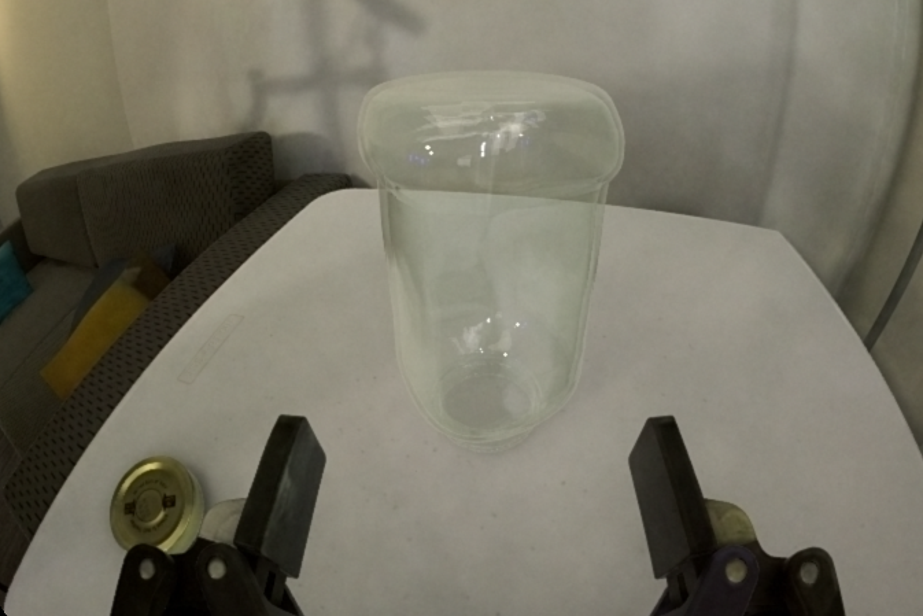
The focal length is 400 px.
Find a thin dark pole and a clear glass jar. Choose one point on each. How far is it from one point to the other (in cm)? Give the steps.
Thin dark pole: at (915, 249), depth ≈ 24.2 cm
Clear glass jar: at (469, 233), depth ≈ 10.4 cm
Offset across the image ≈ 47.5 cm
Depth offset = 24.2 - 10.4 = 13.8 cm
Straight-line distance = √(offset across the image² + depth offset²) = √(47.5² + 13.8²) = 49.5 cm
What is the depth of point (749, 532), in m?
0.061
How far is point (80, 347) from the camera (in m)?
0.365
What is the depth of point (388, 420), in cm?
21.1
